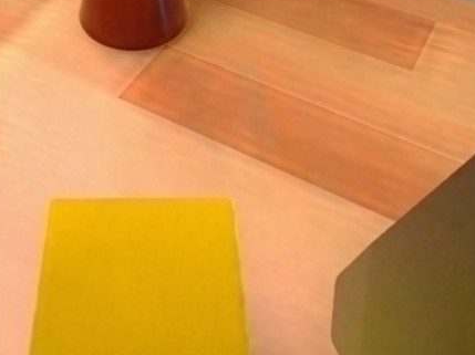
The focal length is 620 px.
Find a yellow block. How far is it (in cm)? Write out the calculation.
Pixel: (121, 352)
Endpoints: (33, 318), (246, 318)
Size in pixels = 246 − 33 = 213 px
Real size ≈ 2.8 cm
Distance = focal length × real size ÷ size in pixels = 620 × 2.8 ÷ 213 = 8.2 cm
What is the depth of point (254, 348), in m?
0.141
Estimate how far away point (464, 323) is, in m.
0.063
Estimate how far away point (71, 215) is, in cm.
9.3
